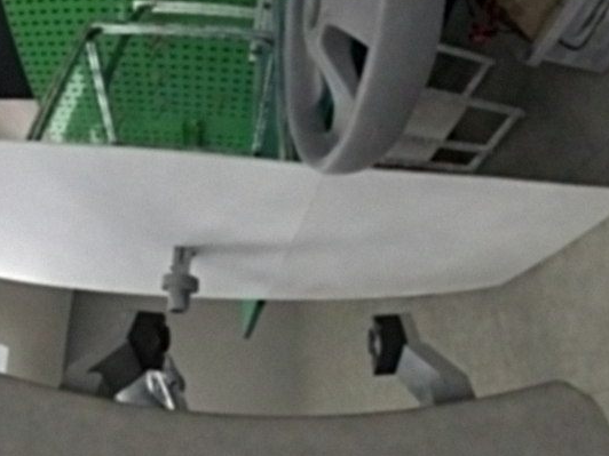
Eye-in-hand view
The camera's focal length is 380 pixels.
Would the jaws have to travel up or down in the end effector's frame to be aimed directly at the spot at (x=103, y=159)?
In the gripper's own frame, pointing straight at the spot at (x=103, y=159) requires the gripper to move down.
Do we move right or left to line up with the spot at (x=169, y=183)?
Left!
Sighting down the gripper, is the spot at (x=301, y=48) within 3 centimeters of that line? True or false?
false
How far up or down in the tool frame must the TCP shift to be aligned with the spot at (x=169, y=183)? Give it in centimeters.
In the gripper frame, the vertical correction needed to align with the spot at (x=169, y=183) is 11.1 centimeters down.
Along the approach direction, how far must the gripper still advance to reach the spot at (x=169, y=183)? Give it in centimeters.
35.6 centimeters more.
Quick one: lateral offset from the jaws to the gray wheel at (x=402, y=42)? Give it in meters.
That's 0.067 meters right.
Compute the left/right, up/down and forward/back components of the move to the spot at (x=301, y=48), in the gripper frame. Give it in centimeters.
The gripper should go 2.3 centimeters right, 6.5 centimeters up and 35.9 centimeters forward.
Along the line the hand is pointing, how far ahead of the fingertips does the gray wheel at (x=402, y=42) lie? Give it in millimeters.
I'd say 96 millimeters.
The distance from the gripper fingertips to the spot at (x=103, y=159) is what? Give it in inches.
Approximately 15.9 inches.
